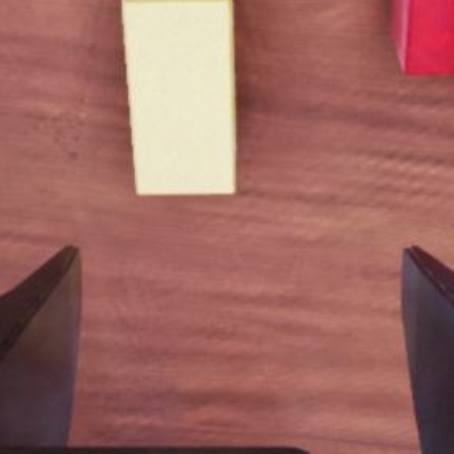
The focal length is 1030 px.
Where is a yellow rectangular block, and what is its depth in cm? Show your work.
Pixel: (174, 55)
Edge pixels: (128, 80), (234, 78)
Span in pixels = √((234 − 128)² + (80 − 78)²) = 106 px
Actual span ≈ 2.9 cm
Distance from the camera = focal length × actual span ÷ span in pixels = 1030 × 2.9 ÷ 106 = 28.2 cm
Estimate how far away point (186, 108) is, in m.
0.288
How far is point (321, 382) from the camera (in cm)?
37.1
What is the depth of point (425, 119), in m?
0.320
